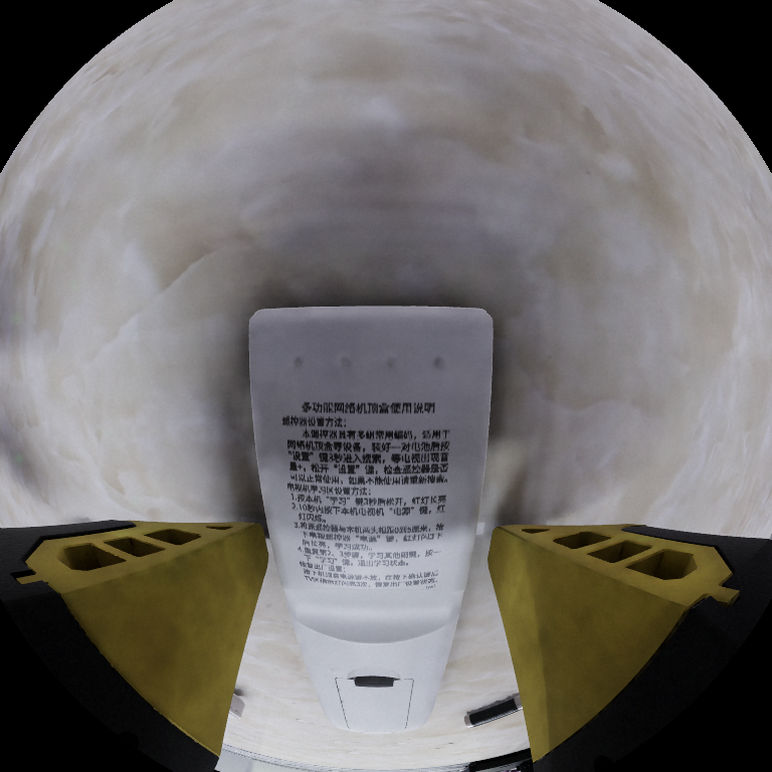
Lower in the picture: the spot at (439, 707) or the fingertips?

the spot at (439, 707)

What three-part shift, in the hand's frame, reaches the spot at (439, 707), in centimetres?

right 3.2 cm, down 13.3 cm, forward 0.6 cm

